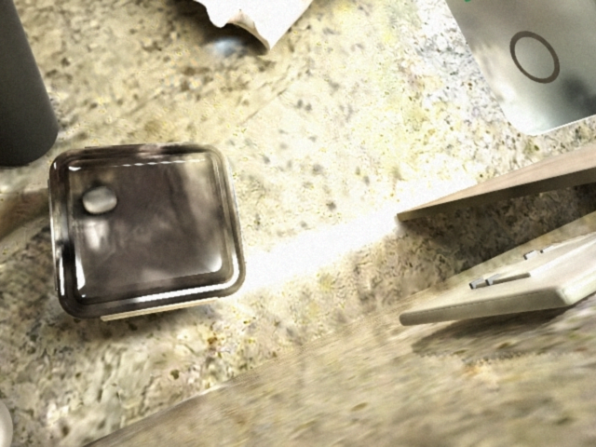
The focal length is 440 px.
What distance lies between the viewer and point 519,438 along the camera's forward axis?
0.082m

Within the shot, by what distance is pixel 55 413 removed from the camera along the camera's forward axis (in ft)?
1.028

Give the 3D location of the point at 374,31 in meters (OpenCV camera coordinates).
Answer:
(0.089, -0.222, 0.510)

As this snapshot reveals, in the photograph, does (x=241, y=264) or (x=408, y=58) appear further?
(x=408, y=58)

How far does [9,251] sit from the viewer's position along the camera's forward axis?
333 mm

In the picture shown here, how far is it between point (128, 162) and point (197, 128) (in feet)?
0.375

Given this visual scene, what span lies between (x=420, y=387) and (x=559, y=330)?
0.151ft

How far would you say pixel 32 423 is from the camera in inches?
12.11

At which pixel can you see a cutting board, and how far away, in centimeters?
[572, 173], 26.0 centimeters

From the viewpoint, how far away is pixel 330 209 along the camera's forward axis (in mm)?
427

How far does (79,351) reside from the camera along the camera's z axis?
329 mm

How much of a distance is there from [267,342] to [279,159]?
171 mm

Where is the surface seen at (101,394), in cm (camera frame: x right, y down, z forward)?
(-14.6, 12.7, 32.5)

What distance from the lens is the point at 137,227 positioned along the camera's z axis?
0.297 m

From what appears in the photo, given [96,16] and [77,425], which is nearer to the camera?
[77,425]

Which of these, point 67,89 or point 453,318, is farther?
point 67,89

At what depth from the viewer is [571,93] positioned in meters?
0.810

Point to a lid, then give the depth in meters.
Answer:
[165,209], 0.307 meters

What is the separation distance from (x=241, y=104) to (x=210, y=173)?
13.3cm
